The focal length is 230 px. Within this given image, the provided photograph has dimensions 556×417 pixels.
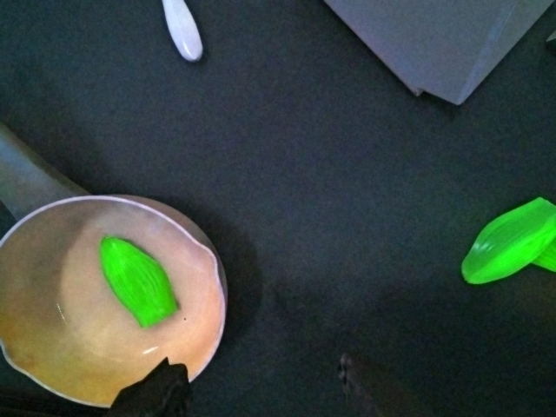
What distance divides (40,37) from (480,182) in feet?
0.87

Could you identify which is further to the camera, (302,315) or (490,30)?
(302,315)

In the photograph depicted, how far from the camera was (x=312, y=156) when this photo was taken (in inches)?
5.40

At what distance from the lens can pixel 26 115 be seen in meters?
0.13

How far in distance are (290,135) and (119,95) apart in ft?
0.32

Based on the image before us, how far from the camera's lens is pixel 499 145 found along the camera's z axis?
0.457 ft

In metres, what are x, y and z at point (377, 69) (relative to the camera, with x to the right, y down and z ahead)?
(0.056, -0.078, 0.130)

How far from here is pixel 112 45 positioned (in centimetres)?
12.4

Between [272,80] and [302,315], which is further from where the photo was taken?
[302,315]

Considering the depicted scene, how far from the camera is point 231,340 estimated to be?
0.515 ft

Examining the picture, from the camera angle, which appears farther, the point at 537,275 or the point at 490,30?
the point at 537,275

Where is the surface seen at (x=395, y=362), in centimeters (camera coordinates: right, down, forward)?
(8.4, 11.0, 16.4)

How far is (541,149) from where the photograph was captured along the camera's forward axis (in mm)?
140

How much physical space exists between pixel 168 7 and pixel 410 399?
186 mm

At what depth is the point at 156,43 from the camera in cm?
12.4

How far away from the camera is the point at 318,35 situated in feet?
0.41

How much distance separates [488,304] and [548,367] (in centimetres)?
7.5
